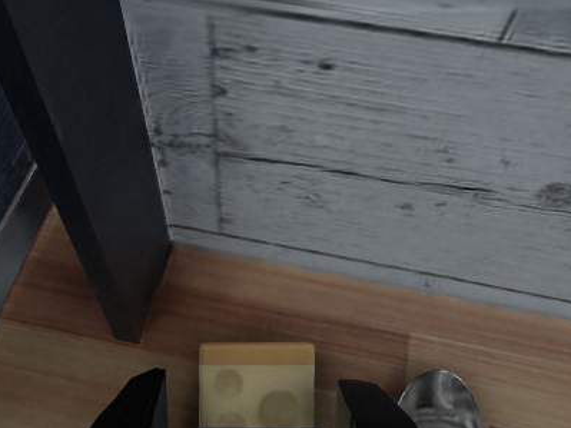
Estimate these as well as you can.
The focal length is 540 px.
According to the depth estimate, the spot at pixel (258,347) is 16.9 cm from the camera.
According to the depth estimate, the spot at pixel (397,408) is 14.8 cm from the camera.
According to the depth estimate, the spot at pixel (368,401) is 15.2 cm from the camera.
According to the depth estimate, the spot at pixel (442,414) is 19.2 cm from the camera.
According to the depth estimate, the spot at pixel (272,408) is 17.3 cm from the camera.
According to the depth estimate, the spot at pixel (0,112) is 23.5 cm from the camera.
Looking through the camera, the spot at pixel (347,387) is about 16.1 cm away.
